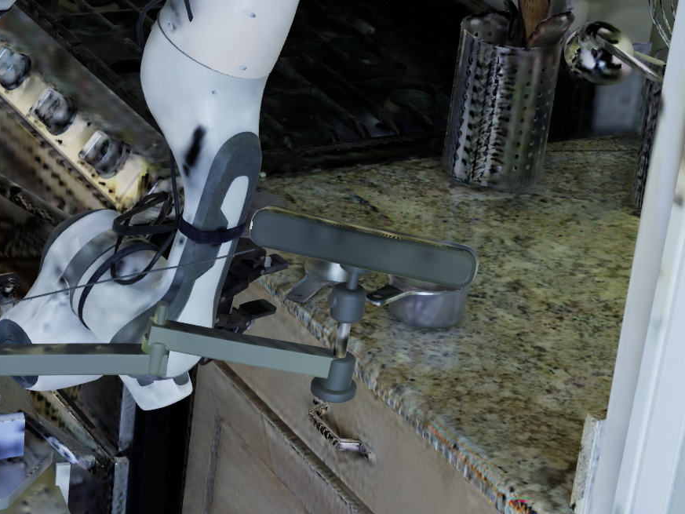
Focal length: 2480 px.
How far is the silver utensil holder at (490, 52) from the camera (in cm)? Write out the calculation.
Physical size ≈ 11.8 cm
Edge pixels: (452, 92), (552, 109)
Apparent size = √((552 - 452)² + (109 - 92)²) = 101 px
Depth = focal length · physical size / apparent size = 2480 · 11.8 / 101 = 289.7 cm
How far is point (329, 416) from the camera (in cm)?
261.3
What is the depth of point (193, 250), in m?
2.20
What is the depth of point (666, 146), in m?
2.07
